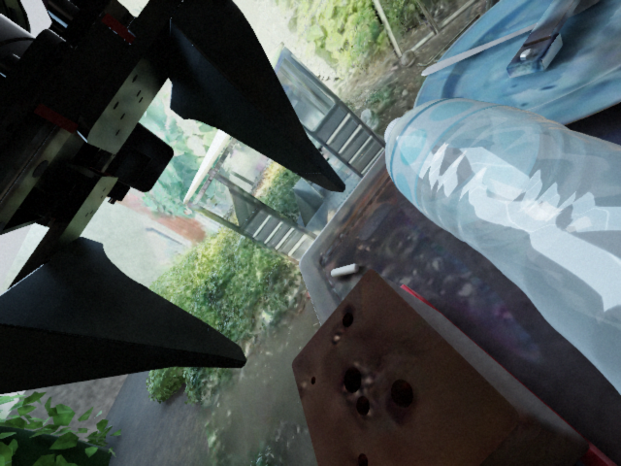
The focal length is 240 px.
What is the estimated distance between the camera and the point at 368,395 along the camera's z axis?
8.7cm

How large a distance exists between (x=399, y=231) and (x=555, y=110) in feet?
0.437

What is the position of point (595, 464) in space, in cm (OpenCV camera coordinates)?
(9.2, 7.5, 7.9)

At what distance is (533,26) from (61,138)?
0.352m

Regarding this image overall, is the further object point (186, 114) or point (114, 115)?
point (186, 114)

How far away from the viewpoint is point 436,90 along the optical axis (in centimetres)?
27.3

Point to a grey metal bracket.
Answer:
[541,57]

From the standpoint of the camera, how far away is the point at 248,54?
0.258 feet

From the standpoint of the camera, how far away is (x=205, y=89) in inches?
3.71

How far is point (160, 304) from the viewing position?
11.0 centimetres

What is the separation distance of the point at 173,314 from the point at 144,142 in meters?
0.129

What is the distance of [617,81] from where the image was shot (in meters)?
0.143

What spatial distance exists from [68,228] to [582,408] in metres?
0.234

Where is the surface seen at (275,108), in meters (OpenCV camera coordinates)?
(-0.013, -0.044, 0.086)

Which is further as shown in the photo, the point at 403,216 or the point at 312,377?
the point at 403,216

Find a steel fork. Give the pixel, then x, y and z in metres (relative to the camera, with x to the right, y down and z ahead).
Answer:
(477, 49), at (0.175, -0.192, 0.255)

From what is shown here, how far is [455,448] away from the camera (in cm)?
6.2

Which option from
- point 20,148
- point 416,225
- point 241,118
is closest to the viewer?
point 20,148

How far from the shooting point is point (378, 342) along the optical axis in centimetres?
9.4
